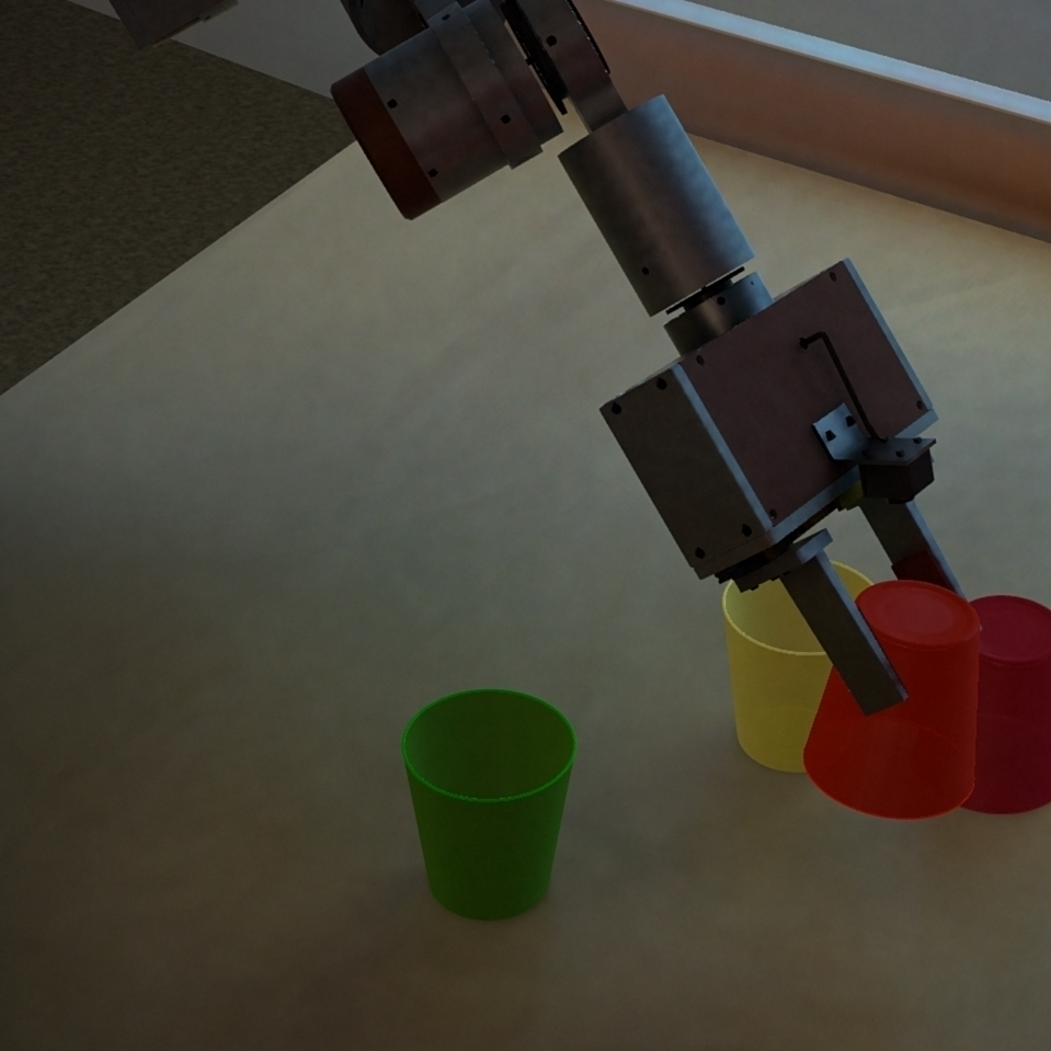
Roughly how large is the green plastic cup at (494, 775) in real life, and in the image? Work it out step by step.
Actual size ~ 10.2 cm
Edge pixels: (477, 689), (522, 912)
Size in pixels = sqrt((522 - 477)**2 + (912 - 689)**2) = 227 px
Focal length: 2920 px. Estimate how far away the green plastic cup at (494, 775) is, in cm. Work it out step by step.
Depth = focal length * actual size / size in pixels = 2920 * 10.2 / 227 = 131.2 cm
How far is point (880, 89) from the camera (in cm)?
186.9
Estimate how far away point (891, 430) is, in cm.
126.1
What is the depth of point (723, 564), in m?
1.190
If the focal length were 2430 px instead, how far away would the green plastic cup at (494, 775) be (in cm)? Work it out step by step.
Depth = focal length * actual size / size in pixels = 2430 * 10.2 / 227 = 109.2 cm
